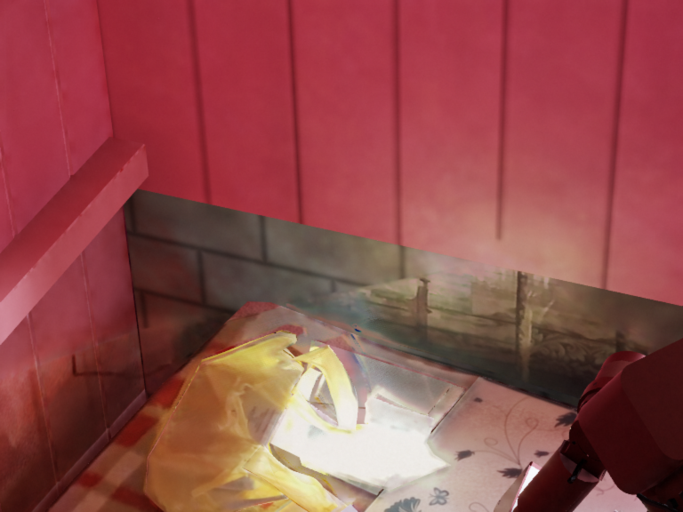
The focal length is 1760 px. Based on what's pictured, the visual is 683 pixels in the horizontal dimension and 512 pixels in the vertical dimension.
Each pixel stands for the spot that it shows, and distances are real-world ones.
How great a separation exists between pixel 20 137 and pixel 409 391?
577mm

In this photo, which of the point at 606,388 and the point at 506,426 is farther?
the point at 506,426

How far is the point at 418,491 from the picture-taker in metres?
2.101

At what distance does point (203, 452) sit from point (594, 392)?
616 millimetres

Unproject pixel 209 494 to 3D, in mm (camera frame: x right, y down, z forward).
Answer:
(-151, 274, 2021)

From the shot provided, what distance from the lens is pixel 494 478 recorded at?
211.4 centimetres

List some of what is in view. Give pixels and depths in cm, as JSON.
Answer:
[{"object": "yellow plastic bag", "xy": [233, 430], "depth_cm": 204.4}, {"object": "paper", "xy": [453, 396], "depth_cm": 221.6}]

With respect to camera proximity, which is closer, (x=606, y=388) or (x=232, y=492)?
(x=606, y=388)

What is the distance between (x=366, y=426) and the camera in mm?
2132

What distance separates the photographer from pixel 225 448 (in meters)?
2.019

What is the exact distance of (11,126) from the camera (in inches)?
83.95

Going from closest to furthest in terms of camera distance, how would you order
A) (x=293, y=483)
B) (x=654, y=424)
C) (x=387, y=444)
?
(x=654, y=424)
(x=293, y=483)
(x=387, y=444)

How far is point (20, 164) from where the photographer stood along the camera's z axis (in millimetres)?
2173

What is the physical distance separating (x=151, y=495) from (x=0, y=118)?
48.3cm

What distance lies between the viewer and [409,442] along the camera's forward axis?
2139mm

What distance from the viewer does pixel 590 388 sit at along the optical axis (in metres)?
1.561

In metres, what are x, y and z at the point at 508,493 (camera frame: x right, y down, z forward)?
(0.161, 0.230, 1.705)

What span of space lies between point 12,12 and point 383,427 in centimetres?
66.4
